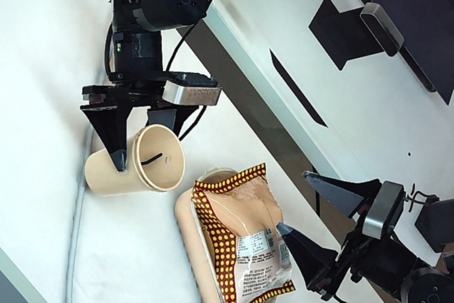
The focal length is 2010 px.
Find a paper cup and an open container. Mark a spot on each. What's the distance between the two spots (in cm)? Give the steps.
Paper cup: pixel (164, 173), depth ≈ 231.5 cm
Open container: pixel (204, 275), depth ≈ 244.5 cm
Gap across the image ≈ 13.6 cm
Depth gap = 244.5 − 231.5 = 13.0 cm
Distance = √(gap across the image² + depth gap²) = √(13.6² + 13.0²) = 18.8 cm
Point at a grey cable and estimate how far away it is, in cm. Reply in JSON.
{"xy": [76, 217], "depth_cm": 233.3}
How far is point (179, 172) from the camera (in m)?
2.300
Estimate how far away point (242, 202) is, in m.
2.409
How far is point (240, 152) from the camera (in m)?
2.576
